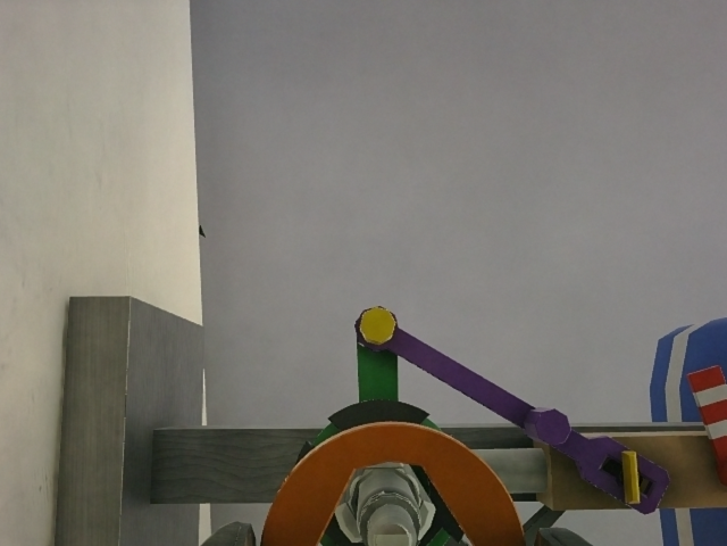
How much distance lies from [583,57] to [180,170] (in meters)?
0.323

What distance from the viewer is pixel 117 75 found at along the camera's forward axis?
38.0 cm

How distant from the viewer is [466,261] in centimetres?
59.4

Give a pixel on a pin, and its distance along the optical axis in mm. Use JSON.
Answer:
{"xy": [382, 322], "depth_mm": 283}

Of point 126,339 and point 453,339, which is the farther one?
point 453,339

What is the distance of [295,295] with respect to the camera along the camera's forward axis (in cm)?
59.9

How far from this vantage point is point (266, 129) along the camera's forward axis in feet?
1.901

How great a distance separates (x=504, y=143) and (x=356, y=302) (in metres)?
0.176

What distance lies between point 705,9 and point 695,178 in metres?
0.130

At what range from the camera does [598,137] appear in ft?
1.898

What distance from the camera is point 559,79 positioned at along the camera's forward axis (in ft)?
1.877

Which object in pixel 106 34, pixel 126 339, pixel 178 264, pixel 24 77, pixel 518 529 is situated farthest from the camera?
pixel 178 264

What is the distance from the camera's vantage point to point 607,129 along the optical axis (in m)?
0.578

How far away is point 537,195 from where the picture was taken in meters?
0.586

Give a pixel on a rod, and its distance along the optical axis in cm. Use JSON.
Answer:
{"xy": [423, 355], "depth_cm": 30.2}

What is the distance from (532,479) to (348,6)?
0.399 meters

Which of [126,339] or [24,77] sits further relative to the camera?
[126,339]

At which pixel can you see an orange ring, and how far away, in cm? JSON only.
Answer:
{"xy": [460, 469], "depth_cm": 13.1}

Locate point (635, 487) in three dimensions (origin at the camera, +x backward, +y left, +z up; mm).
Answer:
(-287, -108, -85)

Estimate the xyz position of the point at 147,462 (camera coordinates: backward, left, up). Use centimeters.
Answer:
(-33.2, 9.9, -8.7)
